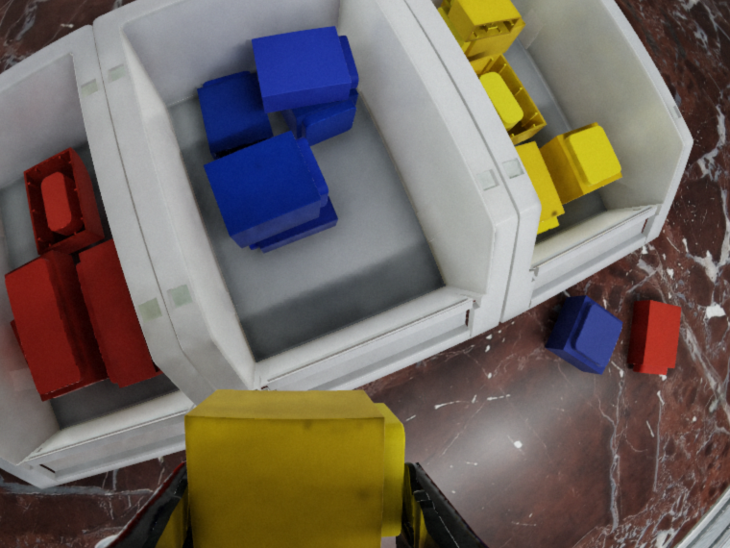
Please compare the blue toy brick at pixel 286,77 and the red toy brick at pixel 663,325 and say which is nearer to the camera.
blue toy brick
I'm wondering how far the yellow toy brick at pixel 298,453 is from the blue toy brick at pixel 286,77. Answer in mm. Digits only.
150
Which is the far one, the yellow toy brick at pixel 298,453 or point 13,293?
point 13,293
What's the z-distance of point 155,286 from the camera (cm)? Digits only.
12.7
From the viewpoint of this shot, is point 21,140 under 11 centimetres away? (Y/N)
N.
